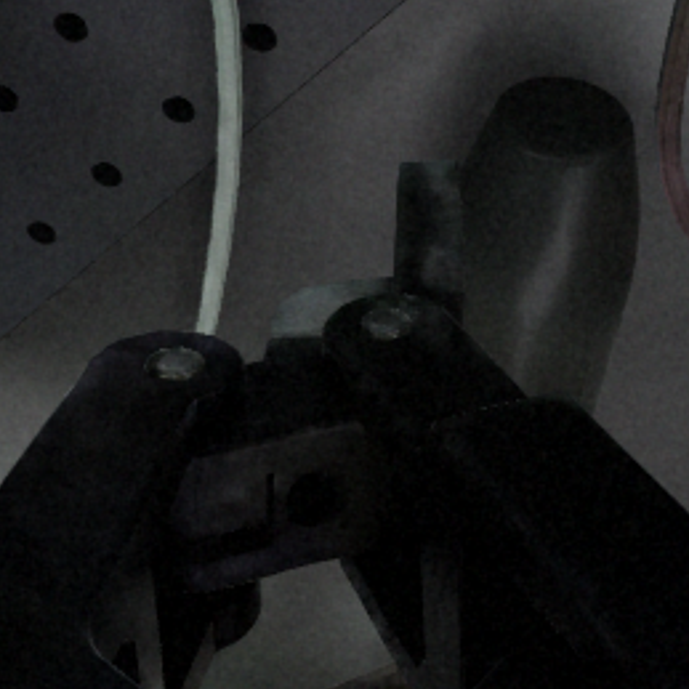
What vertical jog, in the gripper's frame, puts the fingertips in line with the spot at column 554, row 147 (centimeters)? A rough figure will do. Down: 2 cm
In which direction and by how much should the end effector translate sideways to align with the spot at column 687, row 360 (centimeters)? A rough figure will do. Right: 3 cm
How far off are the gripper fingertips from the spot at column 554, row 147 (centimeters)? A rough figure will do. 7 cm
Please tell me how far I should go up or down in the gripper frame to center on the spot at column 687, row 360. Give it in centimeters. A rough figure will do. Down: 9 cm
